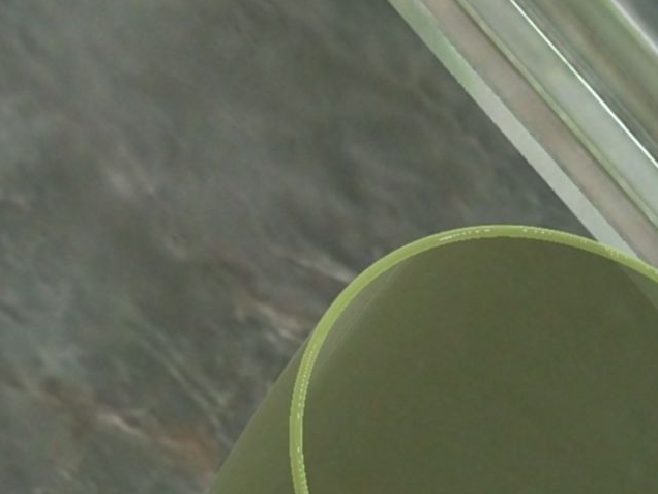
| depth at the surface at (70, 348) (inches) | 24.2 |
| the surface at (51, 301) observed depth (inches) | 24.3 |
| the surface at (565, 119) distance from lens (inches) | 27.7 |
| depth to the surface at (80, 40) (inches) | 25.4 |
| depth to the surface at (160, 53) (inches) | 25.6 |
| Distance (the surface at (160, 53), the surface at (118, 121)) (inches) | 0.7 |
